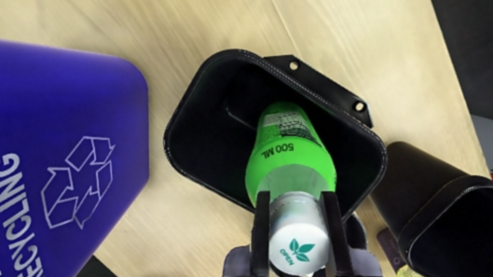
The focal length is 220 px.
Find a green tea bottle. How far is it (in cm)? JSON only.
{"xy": [278, 150], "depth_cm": 13.7}
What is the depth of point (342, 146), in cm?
28.2
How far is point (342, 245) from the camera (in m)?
0.09
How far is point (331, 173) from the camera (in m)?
0.14
